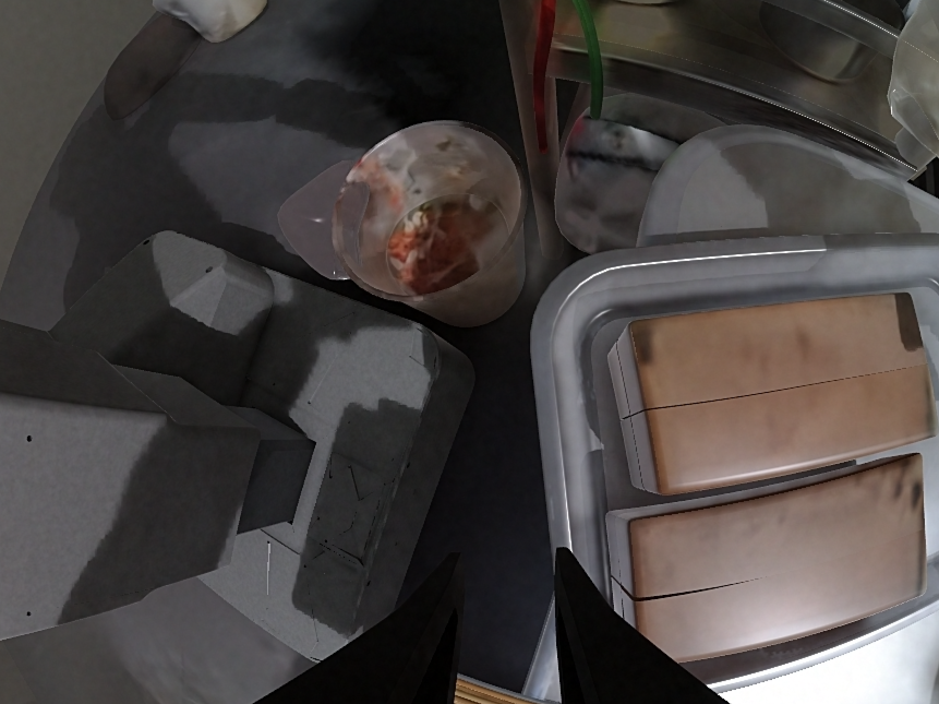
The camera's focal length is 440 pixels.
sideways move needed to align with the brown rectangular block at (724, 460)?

Right: 6.6 centimeters.

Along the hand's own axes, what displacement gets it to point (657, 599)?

Right: 4.7 centimeters, down: 2.7 centimeters, forward: 0.8 centimeters.

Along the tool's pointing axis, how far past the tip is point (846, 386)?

2.9 centimeters.

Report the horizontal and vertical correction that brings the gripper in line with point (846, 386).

Right: 11.3 centimeters, up: 3.7 centimeters.

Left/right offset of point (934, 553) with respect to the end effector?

Right: 21.5 centimeters.

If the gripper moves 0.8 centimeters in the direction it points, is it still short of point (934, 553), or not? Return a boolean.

True

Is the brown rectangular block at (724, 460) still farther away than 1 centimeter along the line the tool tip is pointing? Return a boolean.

True

